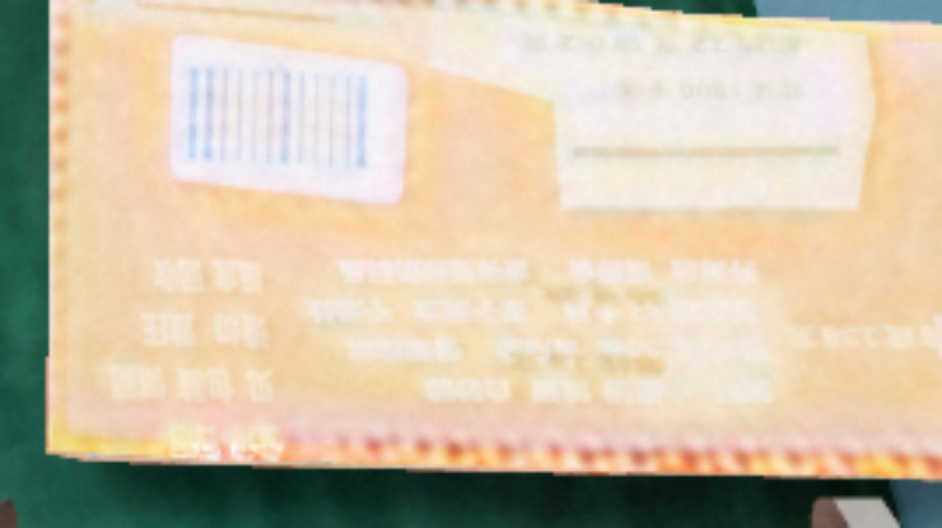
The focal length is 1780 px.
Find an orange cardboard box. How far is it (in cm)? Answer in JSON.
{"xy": [337, 148], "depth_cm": 32.6}
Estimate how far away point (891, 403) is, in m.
0.319
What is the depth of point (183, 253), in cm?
32.4
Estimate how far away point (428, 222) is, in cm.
32.4
